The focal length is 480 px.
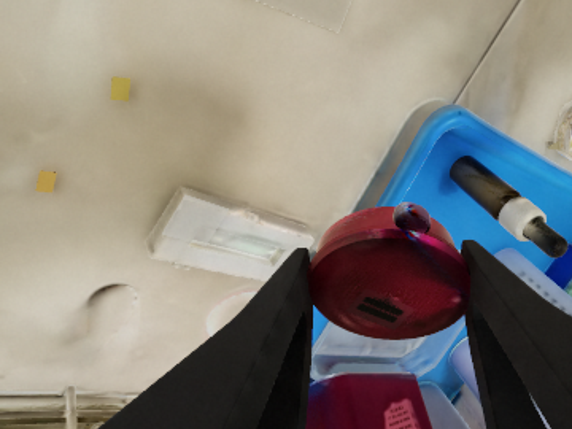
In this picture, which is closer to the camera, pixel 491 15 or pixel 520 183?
pixel 491 15

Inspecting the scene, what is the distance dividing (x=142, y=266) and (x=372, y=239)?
17.9cm

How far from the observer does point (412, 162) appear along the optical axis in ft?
0.802

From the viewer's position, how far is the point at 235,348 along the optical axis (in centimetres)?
7.5

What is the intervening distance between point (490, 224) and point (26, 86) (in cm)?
28.7

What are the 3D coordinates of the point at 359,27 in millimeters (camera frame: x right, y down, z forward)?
(35, -88, 214)

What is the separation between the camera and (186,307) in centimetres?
27.8

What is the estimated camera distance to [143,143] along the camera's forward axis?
215 millimetres

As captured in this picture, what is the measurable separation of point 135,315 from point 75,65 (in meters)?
0.134

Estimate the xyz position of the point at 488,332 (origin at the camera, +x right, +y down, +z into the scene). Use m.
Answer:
(0.044, 0.025, 0.099)

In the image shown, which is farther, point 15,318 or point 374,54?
point 15,318

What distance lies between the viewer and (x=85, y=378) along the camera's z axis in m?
0.282

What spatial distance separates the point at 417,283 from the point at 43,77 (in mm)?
159

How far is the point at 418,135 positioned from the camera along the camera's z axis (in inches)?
9.51

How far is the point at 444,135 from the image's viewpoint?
26.6 cm

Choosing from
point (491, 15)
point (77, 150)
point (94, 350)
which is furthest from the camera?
point (94, 350)

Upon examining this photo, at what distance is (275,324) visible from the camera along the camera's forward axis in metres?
0.082
